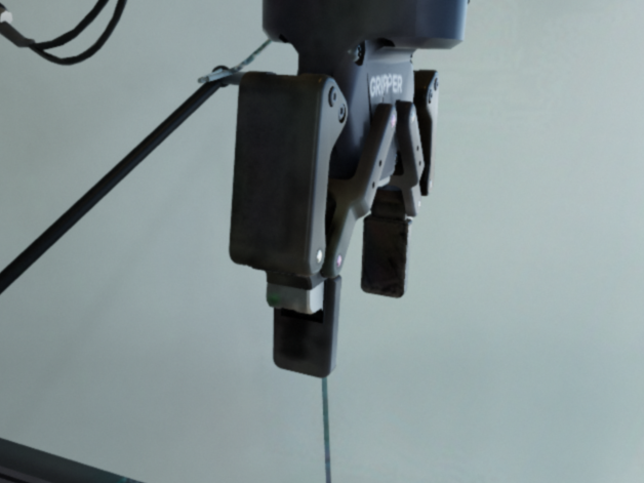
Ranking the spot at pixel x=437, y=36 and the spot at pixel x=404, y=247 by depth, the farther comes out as the spot at pixel x=404, y=247.
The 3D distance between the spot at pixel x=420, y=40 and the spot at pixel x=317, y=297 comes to 92 millimeters.
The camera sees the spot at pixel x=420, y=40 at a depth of 222 millimeters.
